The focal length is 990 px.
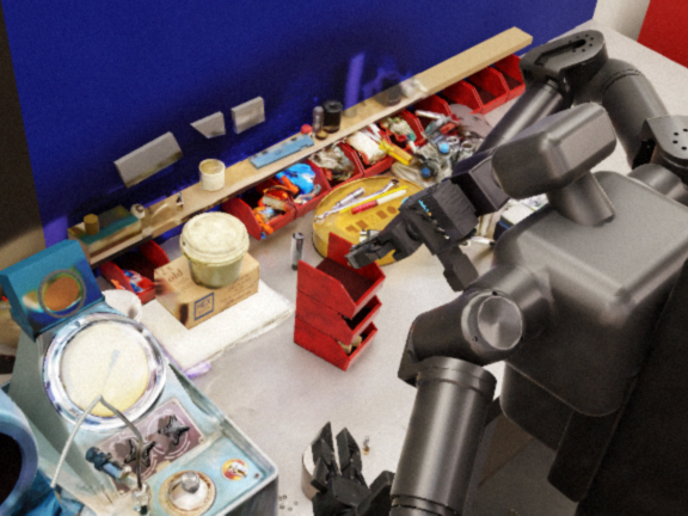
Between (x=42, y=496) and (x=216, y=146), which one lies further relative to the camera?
(x=216, y=146)

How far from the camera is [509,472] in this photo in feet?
9.247

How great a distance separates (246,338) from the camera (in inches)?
75.69

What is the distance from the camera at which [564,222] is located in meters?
1.260

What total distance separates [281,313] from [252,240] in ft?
0.753

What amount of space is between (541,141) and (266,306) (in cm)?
89.4

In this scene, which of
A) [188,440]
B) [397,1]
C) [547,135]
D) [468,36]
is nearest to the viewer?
[547,135]

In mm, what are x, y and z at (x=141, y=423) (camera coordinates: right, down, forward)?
(-321, 262, 1569)

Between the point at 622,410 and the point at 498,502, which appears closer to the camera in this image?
the point at 622,410

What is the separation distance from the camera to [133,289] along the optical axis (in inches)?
76.50

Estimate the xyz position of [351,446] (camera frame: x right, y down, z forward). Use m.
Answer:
(0.012, 0.301, 1.588)

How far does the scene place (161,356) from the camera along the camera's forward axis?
161.5 centimetres

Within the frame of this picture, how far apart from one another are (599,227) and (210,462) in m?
0.723

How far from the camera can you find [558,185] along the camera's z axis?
1.224 meters

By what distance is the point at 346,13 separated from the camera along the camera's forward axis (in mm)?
2112

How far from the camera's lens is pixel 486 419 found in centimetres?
190.1

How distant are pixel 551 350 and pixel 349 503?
40.8cm
